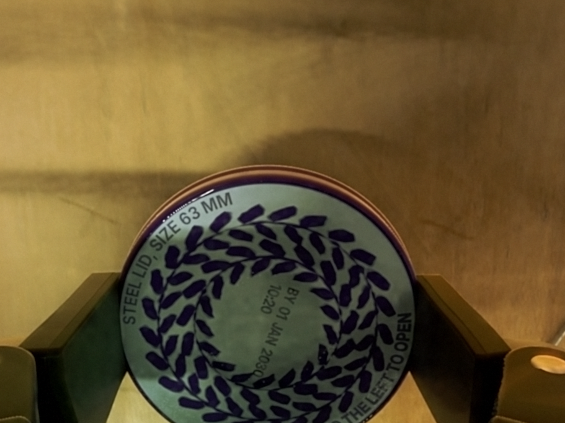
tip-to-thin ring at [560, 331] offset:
right by 9.4 cm, then down by 2.6 cm, then forward by 4.0 cm
